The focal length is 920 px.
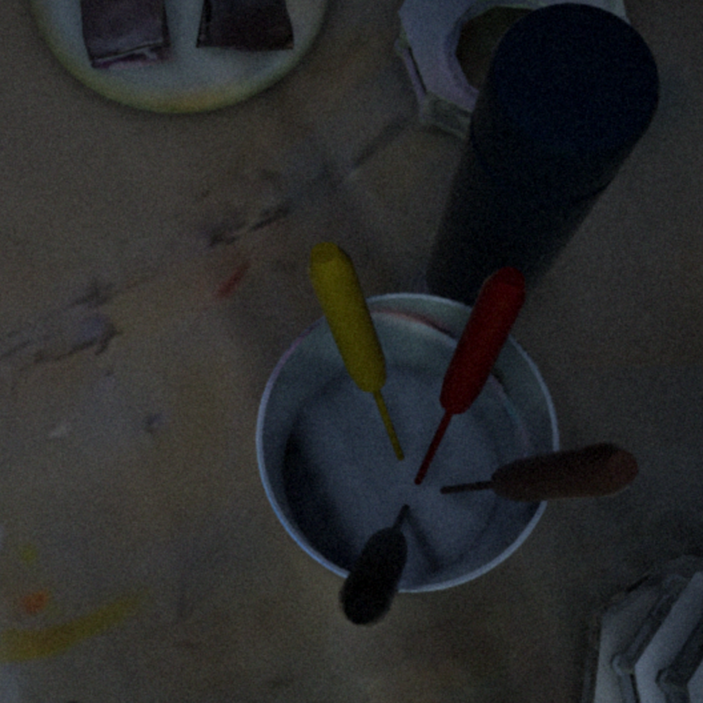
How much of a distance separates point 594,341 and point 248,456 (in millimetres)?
194

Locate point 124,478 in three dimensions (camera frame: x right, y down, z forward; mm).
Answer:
(-115, 65, 469)

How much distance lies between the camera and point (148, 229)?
19.87 inches

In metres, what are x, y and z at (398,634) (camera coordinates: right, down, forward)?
(0.023, 0.140, 0.453)

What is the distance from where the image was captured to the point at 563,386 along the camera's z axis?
488mm

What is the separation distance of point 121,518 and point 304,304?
0.478ft

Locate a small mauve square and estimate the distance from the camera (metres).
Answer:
[229,3], 0.517 metres

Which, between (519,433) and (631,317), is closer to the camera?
(519,433)

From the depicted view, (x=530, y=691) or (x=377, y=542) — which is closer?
(x=377, y=542)

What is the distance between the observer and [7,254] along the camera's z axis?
1.635ft

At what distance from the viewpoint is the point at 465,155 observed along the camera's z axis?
360mm

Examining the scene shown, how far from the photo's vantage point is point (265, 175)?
515mm

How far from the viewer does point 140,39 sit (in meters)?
0.498

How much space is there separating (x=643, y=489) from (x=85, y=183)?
1.119ft

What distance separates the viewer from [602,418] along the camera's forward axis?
0.485 metres

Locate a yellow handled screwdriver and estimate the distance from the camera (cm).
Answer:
(352,341), 37.4 cm

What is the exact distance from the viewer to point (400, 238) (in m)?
0.508

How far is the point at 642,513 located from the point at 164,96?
1.113 feet

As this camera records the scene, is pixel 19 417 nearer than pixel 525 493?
No
